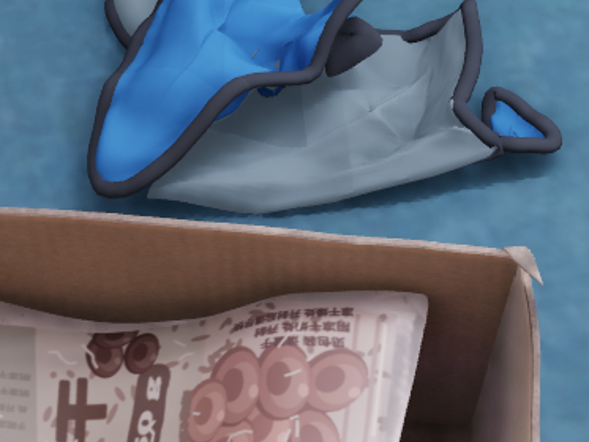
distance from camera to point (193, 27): 1.17 meters
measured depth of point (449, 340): 1.04 meters
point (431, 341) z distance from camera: 1.05 meters
